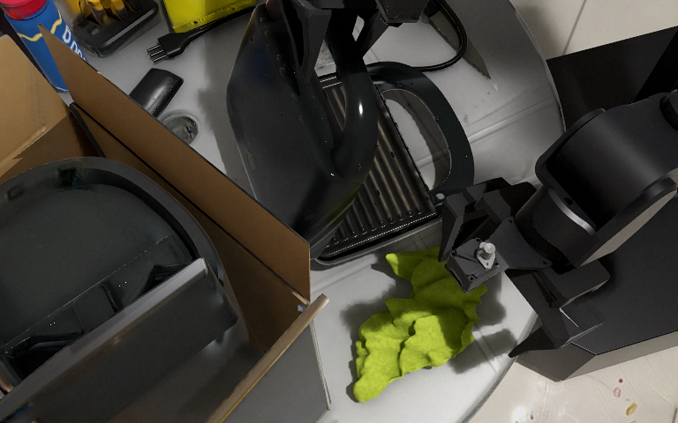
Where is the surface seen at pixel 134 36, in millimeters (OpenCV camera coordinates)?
(-263, -226, 840)

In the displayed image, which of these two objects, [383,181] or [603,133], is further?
[383,181]

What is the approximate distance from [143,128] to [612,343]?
97.0 cm

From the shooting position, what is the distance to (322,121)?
21.93 inches

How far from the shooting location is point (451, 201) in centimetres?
53.3

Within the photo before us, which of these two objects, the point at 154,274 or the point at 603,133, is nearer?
the point at 154,274

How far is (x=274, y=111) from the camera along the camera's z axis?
1.939ft

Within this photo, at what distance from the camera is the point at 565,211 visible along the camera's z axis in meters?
0.448

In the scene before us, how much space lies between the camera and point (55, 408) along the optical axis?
29.7 centimetres

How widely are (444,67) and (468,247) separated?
0.407 metres

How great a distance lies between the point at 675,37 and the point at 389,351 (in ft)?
2.347

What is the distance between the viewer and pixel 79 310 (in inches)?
14.55

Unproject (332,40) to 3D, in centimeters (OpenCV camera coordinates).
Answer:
(-0.5, -13.9, 52.8)

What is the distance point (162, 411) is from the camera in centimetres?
41.3

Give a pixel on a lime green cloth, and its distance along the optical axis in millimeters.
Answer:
(418, 322), 619 millimeters

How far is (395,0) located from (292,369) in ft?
0.824

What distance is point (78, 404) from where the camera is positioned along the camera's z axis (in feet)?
1.013

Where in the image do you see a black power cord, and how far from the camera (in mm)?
[175, 48], 817 mm

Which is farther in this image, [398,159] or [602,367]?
[602,367]
